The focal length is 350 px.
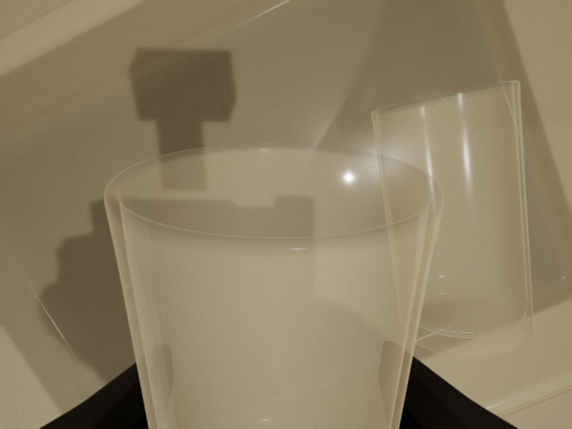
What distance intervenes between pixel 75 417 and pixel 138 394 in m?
0.017

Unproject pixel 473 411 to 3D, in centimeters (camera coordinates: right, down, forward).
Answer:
(3.5, 3.7, 6.6)

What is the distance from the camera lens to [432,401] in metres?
0.072

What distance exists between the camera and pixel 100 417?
0.218ft

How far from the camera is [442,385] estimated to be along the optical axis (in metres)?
0.076

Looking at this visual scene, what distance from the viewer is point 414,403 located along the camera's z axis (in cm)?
8.1

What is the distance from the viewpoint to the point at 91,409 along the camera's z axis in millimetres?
69

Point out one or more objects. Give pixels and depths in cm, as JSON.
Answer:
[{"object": "clear glass", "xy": [267, 232], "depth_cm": 10.8}]

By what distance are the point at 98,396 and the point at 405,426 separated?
0.073 metres

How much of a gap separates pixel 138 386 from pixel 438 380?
0.222 ft

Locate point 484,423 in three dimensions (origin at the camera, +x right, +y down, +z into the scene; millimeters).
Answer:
(35, 37, 63)

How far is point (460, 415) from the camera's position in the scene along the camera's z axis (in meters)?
0.065

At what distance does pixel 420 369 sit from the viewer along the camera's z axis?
84 mm

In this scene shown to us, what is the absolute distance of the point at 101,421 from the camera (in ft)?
0.216
